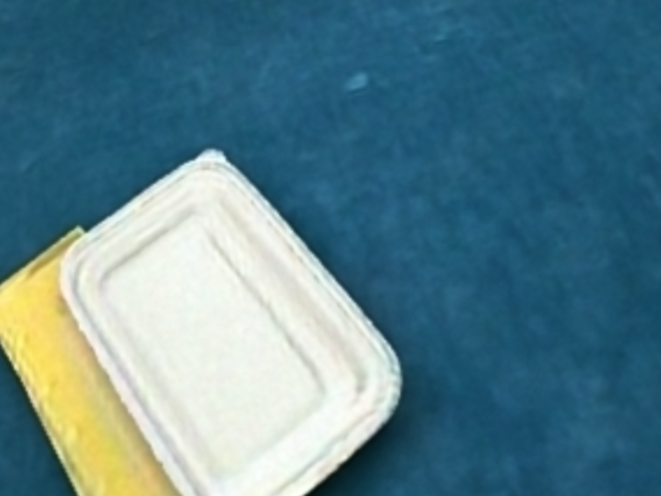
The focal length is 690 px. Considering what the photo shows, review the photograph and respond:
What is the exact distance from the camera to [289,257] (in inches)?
15.63

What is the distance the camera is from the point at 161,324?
0.39 meters

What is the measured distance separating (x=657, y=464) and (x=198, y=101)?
343mm

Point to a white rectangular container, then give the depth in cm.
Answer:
(245, 406), 37.4 cm

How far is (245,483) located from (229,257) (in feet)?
0.39

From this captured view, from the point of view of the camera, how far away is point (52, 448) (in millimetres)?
400

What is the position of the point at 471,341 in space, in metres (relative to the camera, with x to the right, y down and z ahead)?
(0.078, 0.048, 0.409)

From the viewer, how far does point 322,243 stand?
0.43 metres

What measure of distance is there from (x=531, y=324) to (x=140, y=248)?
0.23 meters

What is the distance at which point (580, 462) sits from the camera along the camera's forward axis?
15.21 inches

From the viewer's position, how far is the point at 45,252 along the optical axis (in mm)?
423

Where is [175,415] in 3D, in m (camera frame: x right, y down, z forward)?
(-0.082, 0.084, 0.373)

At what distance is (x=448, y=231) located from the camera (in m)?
0.43

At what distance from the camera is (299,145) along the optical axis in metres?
0.46

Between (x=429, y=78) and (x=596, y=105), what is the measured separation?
10.9cm
